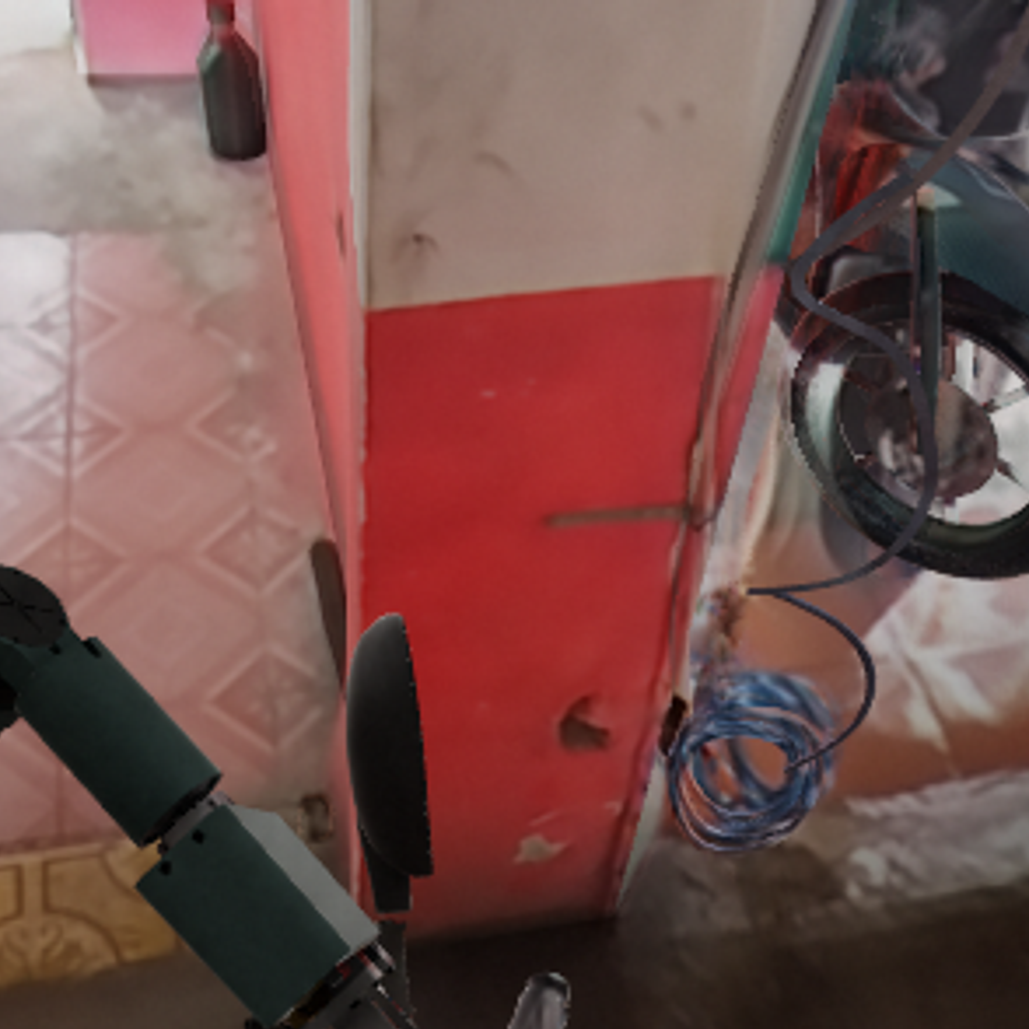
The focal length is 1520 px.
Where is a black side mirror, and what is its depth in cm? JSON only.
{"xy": [369, 712], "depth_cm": 78.1}
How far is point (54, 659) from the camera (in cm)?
63.9
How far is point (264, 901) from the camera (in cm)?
56.4
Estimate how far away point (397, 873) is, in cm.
79.4
